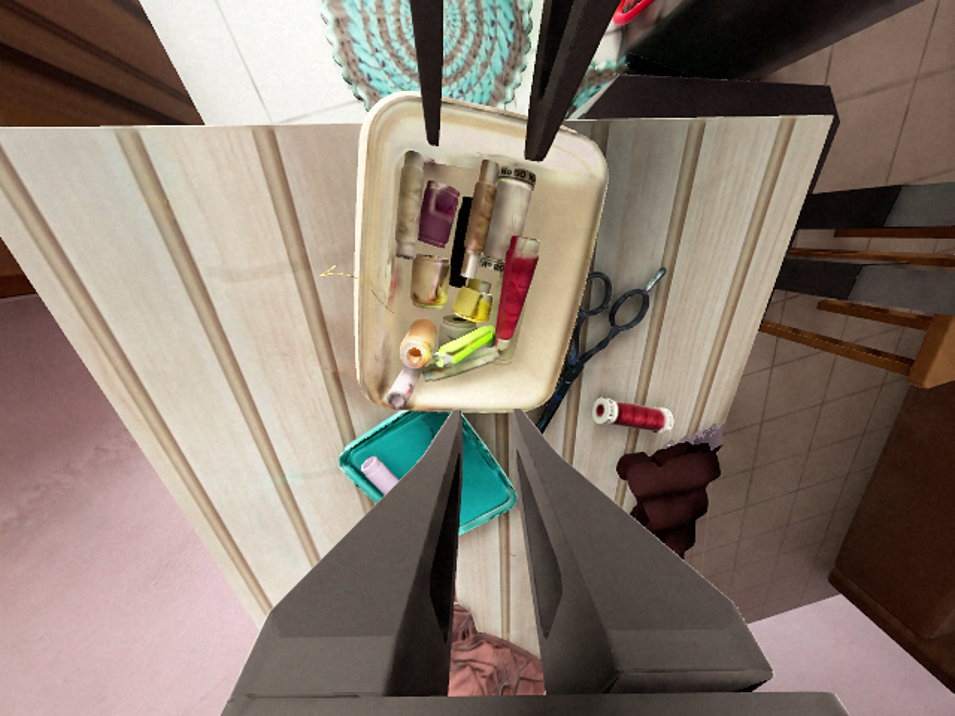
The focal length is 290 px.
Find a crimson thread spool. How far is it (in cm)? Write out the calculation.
Location: (517, 293)
Endpoints: (506, 350), (525, 237)
Span in the image = √((525 − 506)² + (350 − 237)²) = 115 px
Physical span ≈ 6.0 cm
Depth = focal length × physical span / span in the image = 290 × 6.0 / 115 = 15.1 cm
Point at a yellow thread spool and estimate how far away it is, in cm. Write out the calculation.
Location: (479, 311)
Endpoints: (468, 318), (481, 280)
Span in the image = √((481 − 468)² + (318 − 280)²) = 40 px
Physical span ≈ 2.2 cm
Depth = focal length × physical span / span in the image = 290 × 2.2 / 40 = 15.9 cm
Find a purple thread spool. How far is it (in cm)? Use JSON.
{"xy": [431, 228], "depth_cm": 14.7}
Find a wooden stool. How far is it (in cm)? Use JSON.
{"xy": [940, 352], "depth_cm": 68.8}
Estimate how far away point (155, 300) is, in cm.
16.0
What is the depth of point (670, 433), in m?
0.253
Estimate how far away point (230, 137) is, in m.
0.138
